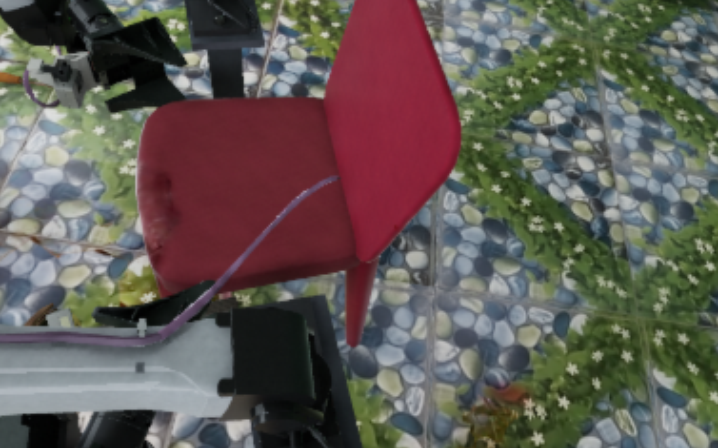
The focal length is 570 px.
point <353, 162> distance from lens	72.5 centimetres
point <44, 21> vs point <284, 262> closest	point <284, 262>
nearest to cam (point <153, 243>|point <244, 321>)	point <244, 321>
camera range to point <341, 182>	76.4 centimetres
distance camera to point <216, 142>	78.6 centimetres
